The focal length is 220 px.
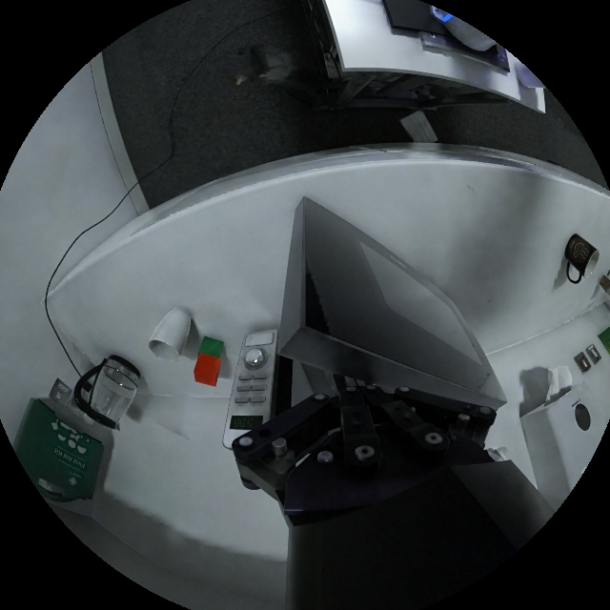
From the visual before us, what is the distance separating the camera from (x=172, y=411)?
0.677 meters

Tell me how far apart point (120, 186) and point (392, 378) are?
4.828 feet

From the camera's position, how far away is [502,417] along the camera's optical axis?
40.6cm

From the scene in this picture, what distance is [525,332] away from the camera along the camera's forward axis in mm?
511

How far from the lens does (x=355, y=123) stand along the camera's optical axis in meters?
0.833

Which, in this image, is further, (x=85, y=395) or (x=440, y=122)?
(x=440, y=122)

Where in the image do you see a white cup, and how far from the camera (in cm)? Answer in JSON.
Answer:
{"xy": [172, 326], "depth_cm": 37.3}

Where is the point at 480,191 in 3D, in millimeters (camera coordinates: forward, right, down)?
(259, 294, -191)

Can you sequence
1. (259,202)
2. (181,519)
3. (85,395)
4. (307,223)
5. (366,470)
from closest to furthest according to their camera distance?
(366,470) < (307,223) < (259,202) < (181,519) < (85,395)

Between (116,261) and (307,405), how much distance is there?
47.9 cm

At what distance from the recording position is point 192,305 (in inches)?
16.64

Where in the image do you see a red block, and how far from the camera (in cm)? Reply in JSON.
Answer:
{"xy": [203, 369], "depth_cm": 42.1}

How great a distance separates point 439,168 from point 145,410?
1.160 meters

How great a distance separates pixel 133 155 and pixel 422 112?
1.627 meters

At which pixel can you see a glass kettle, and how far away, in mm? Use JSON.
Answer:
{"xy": [114, 381], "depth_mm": 507}

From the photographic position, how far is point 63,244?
1.685ft

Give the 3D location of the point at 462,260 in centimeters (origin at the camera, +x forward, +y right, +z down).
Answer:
(35.1, 30.3, -8.5)

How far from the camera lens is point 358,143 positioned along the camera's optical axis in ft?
2.964

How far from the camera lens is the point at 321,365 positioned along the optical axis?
115 millimetres

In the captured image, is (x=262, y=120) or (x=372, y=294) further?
(x=262, y=120)
